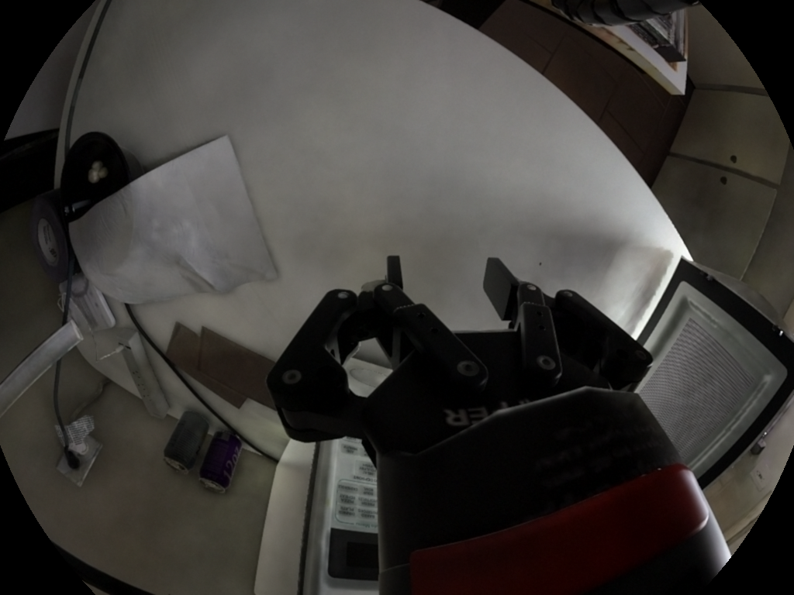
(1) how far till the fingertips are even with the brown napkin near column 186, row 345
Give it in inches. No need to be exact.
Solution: 5in.
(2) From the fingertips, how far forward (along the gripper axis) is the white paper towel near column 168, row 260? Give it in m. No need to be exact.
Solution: 0.12m.
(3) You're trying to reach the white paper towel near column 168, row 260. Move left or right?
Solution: Left.
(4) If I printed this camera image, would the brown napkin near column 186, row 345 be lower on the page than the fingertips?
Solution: Yep.
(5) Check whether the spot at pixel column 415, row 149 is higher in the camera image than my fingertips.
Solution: Yep.
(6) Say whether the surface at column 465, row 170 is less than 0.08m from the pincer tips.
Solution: Nope.
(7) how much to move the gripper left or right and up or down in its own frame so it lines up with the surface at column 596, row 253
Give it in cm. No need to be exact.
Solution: Right by 25cm and down by 4cm.
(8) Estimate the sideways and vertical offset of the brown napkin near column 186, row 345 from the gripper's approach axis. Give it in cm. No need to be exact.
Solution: Left by 35cm and down by 18cm.
